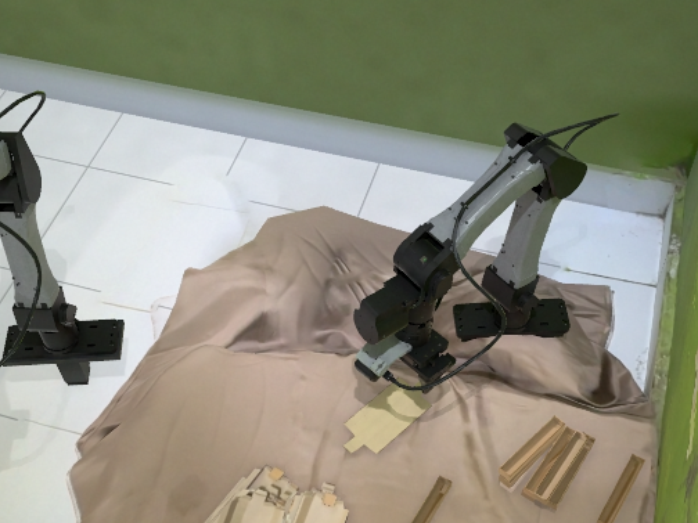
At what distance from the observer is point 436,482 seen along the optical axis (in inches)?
61.12

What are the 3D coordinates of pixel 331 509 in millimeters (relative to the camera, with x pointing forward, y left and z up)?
(1524, 27, -387)

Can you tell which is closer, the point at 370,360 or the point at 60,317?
the point at 370,360

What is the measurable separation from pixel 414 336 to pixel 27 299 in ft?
2.081

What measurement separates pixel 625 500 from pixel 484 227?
49.6 centimetres

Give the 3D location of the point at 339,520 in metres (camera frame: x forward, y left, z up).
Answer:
(1.509, 0.014, -0.400)

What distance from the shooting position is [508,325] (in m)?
1.720

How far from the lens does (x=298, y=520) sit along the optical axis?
150.4cm

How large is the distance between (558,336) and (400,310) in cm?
45.5

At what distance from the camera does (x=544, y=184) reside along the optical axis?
4.780 feet

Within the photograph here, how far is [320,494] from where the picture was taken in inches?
60.46

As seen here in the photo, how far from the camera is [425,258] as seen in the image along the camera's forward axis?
1378 mm

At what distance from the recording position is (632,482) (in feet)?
5.108

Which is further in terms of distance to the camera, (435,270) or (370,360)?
(370,360)

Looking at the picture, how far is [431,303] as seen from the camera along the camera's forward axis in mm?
1434

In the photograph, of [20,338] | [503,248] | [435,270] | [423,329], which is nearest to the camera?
[20,338]

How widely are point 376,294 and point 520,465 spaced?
383mm
